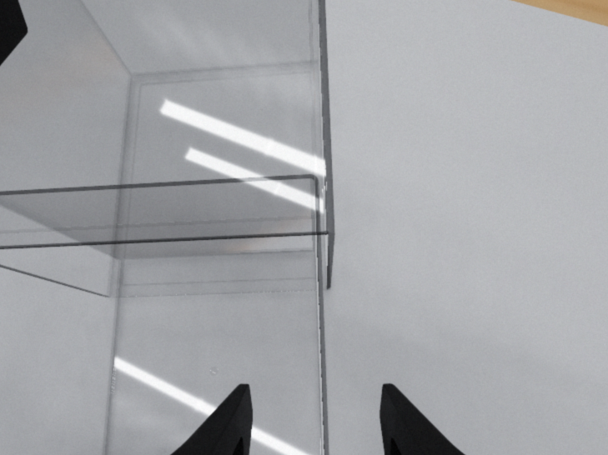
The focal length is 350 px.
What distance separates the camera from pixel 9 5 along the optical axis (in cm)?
12.2

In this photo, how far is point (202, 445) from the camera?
0.213 feet

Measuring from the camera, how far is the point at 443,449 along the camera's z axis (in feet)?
0.206

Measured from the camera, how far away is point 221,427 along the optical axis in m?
0.072
